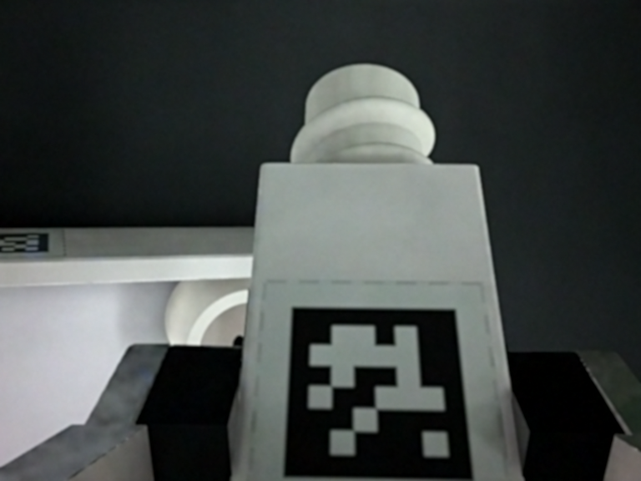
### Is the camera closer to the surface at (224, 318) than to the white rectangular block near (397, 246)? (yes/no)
no

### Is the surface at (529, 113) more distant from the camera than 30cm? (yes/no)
no

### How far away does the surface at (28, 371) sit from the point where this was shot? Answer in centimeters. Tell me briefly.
It's 16.7cm away.

